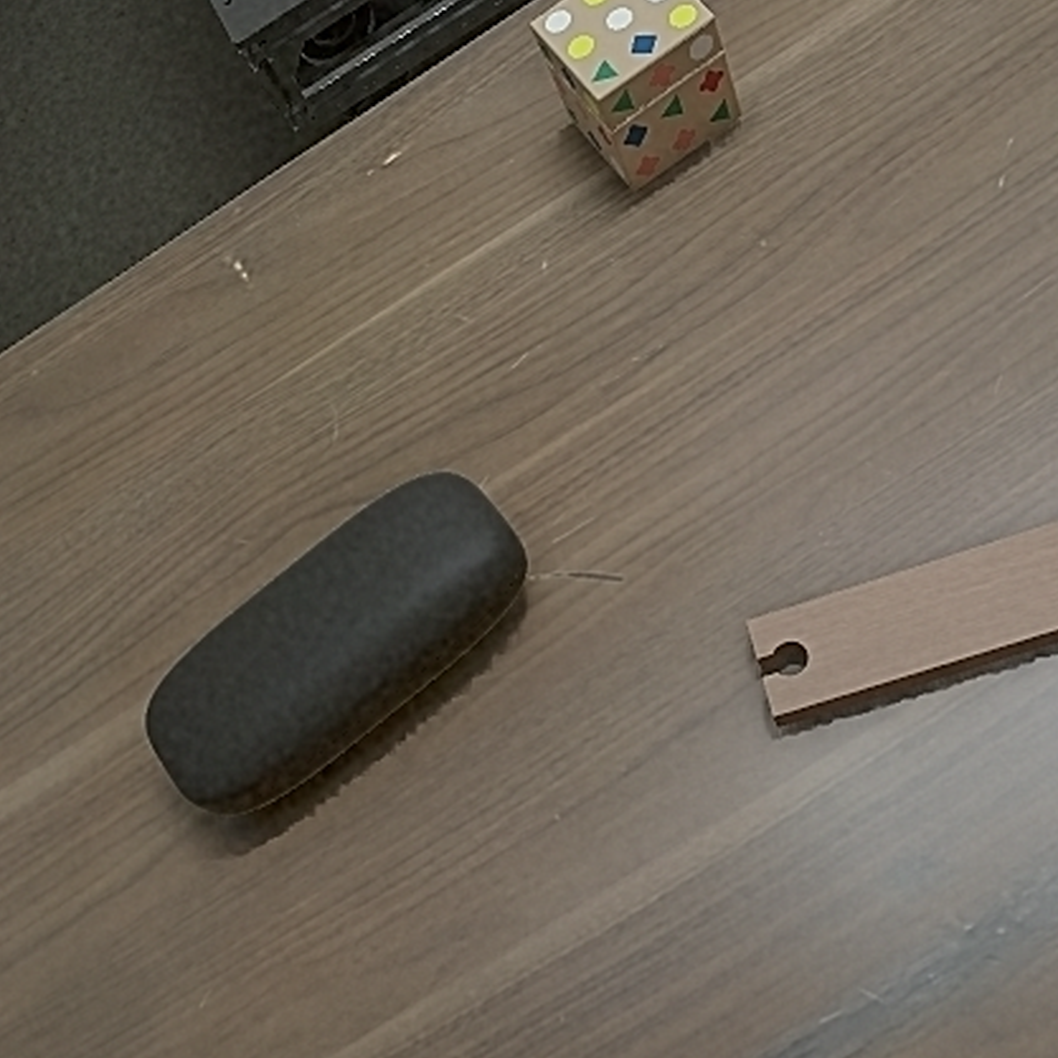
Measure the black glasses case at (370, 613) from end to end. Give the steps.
Actual size ≈ 15.7 cm
Opposite edges: (169, 776), (499, 511)
Apparent size = √((499 - 169)² + (776 - 511)²) = 423 px
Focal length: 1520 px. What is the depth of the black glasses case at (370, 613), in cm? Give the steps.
Depth = focal length · actual size / apparent size = 1520 · 15.7 / 423 = 56.4 cm
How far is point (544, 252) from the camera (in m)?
0.643
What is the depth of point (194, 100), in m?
2.022
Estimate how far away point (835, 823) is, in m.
0.519
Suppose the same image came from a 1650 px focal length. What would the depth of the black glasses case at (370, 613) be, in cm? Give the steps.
Depth = focal length · actual size / apparent size = 1650 · 15.7 / 423 = 61.2 cm
